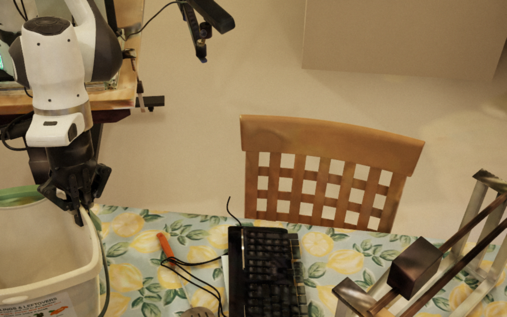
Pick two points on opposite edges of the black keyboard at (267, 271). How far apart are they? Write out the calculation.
Real size ~ 14.0 cm
Endpoints: (228, 271), (293, 271)
Size in pixels = 293 - 228 = 65 px
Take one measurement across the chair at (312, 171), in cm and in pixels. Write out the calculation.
Real size ~ 38.1 cm
Endpoints: (245, 164), (405, 181)
Size in pixels = sqrt((405 - 245)**2 + (181 - 164)**2) = 161 px
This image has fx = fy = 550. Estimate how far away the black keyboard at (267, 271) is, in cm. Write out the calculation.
Depth = focal length * real size / size in pixels = 550 * 14.0 / 65 = 118.5 cm
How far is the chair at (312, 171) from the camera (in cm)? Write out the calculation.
Depth = focal length * real size / size in pixels = 550 * 38.1 / 161 = 130.2 cm
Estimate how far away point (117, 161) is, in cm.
262.3
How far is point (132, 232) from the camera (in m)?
1.29
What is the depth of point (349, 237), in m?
1.29
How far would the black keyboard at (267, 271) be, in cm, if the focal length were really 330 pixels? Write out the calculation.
Depth = focal length * real size / size in pixels = 330 * 14.0 / 65 = 71.1 cm
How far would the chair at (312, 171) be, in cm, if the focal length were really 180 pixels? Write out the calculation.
Depth = focal length * real size / size in pixels = 180 * 38.1 / 161 = 42.6 cm
